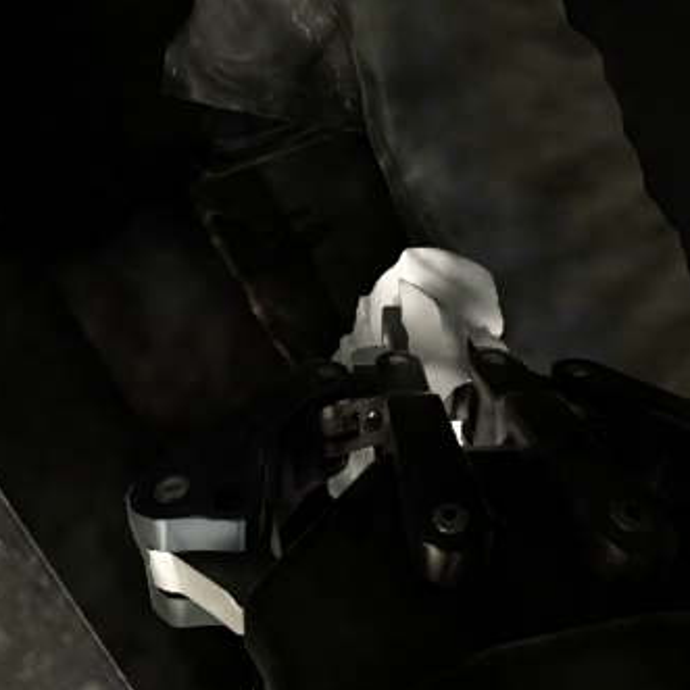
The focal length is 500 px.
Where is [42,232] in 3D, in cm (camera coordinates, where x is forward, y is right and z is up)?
(59.1, -37.9, 14.3)

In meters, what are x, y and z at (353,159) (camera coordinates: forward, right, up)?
(0.614, 0.008, 0.238)

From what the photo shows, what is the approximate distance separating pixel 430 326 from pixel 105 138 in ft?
1.435

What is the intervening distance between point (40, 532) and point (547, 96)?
28.0 centimetres

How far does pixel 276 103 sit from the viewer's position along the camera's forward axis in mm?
267

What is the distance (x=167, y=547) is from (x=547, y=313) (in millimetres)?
211

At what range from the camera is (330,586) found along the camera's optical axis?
72 millimetres

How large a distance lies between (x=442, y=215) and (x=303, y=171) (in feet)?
1.377

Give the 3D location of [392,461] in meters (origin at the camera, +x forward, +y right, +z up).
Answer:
(0.096, 0.009, -0.021)

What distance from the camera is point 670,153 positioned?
32.8cm

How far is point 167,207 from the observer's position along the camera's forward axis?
71.3 centimetres

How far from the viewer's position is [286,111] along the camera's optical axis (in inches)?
10.66

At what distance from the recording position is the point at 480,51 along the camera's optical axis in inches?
9.00

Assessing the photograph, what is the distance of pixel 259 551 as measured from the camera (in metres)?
0.084

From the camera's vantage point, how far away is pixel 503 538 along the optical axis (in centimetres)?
8.1

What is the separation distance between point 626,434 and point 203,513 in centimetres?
9.1

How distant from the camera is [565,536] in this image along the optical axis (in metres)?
0.081
